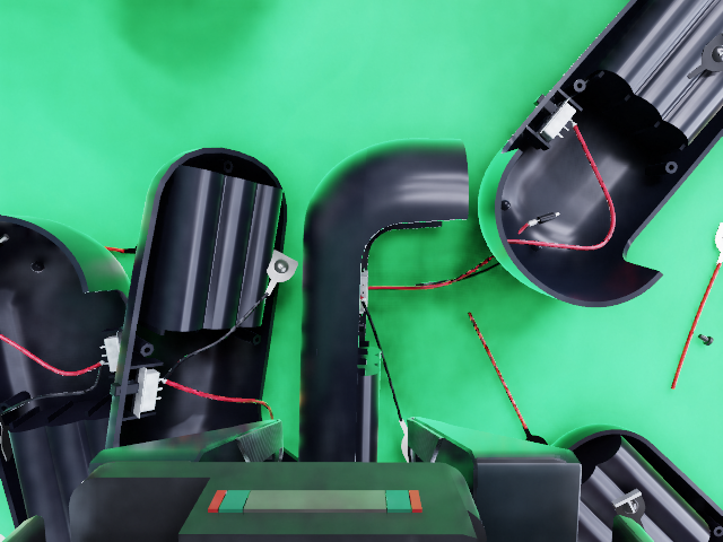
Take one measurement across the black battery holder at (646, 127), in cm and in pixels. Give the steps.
Actual size ≈ 6.2 cm
Edges: (535, 106), (692, 172)
Size in the image = sqrt((692 - 535)^2 + (172 - 106)^2) = 170 px
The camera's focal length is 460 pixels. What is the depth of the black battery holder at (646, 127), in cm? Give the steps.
Distance from the camera = focal length * actual size / size in the image = 460 * 6.2 / 170 = 16.8 cm
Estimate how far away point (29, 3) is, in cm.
17.9
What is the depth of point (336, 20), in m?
0.181
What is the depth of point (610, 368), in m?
0.197
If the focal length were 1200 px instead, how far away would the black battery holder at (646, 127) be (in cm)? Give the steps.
Distance from the camera = focal length * actual size / size in the image = 1200 * 6.2 / 170 = 43.8 cm
